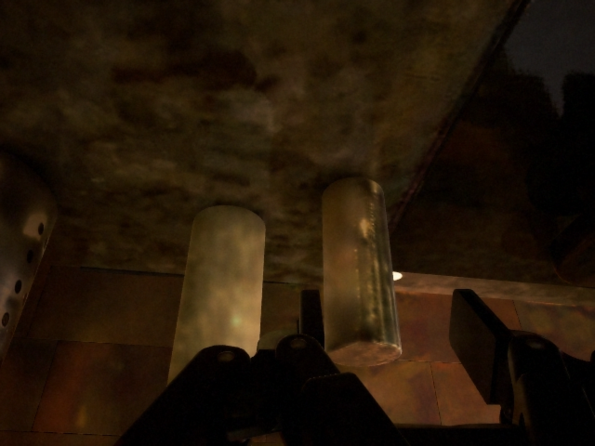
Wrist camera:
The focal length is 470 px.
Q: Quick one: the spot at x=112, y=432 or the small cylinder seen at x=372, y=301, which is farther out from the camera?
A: the spot at x=112, y=432
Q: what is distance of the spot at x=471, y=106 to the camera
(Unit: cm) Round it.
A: 17 centimetres
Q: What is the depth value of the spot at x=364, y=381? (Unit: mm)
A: 273 millimetres
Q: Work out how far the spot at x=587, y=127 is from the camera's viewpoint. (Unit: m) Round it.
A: 0.18 metres
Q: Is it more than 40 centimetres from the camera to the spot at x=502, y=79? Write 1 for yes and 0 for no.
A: 0
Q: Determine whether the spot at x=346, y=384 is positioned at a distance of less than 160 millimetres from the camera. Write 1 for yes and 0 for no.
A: 1
